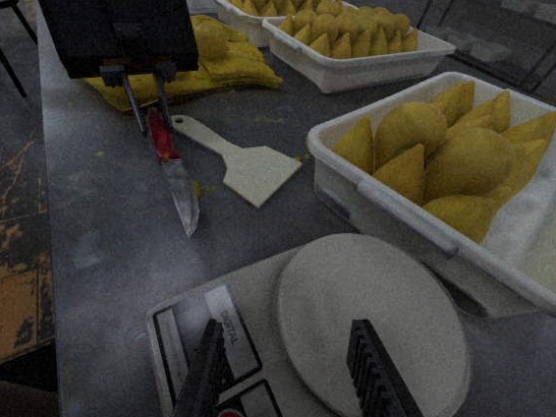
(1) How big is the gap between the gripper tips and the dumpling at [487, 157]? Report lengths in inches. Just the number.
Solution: 8.6
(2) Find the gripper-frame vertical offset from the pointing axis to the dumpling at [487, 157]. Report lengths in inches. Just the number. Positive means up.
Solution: 2.3
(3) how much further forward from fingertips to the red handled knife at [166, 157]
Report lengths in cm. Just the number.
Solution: 19.6
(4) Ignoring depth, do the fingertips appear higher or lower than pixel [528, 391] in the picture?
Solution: Higher.
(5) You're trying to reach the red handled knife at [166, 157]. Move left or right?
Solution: left
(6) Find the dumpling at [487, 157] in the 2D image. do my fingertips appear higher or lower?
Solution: Lower.
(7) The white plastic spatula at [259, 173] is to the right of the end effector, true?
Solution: No.
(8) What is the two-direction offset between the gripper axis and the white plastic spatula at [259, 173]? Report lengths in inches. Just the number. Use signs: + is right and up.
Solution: [-0.9, 0.8]
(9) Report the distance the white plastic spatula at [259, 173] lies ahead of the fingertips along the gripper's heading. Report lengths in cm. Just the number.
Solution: 25.5
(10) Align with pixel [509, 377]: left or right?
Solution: right
